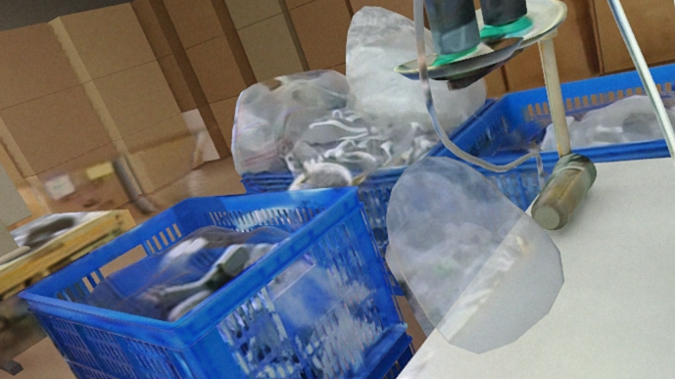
Please work out how wide the translucent bag at (483, 252) is. Use a full sentence. The breadth of the translucent bag at (483, 252) is about 17.1 centimeters.
Pick the farther one: the translucent bag at (483, 252) or the thread stand at (547, 7). Use a full sentence. Of the pair the translucent bag at (483, 252) and the thread stand at (547, 7), the one farther out is the thread stand.
In three-dimensional space, how far apart are the thread stand at (547, 7) and the translucent bag at (483, 252)? Use a full sentence. The distance separating the thread stand at (547, 7) and the translucent bag at (483, 252) is roughly 28.7 centimeters.
